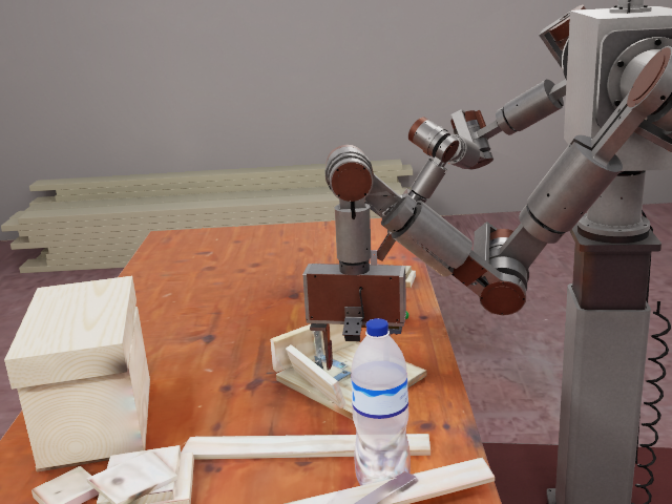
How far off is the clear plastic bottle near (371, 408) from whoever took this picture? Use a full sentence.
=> The clear plastic bottle near (371, 408) has a depth from the camera of 100.4 centimeters.
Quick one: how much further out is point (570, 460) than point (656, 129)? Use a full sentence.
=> The camera's distance to point (570, 460) is greater than its distance to point (656, 129) by 56.3 centimeters.
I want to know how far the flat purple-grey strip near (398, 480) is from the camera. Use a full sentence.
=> From where the picture was taken, the flat purple-grey strip near (398, 480) is about 103.2 centimeters away.
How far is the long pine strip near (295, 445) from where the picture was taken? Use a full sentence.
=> The camera depth at the long pine strip near (295, 445) is 118.1 centimeters.
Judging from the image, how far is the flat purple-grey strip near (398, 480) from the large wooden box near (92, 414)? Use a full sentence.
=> The estimated distance from the large wooden box near (92, 414) to the flat purple-grey strip near (398, 480) is 48.8 centimeters.
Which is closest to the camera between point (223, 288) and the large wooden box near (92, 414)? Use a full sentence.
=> Of point (223, 288) and the large wooden box near (92, 414), the shallower in depth is the large wooden box near (92, 414).
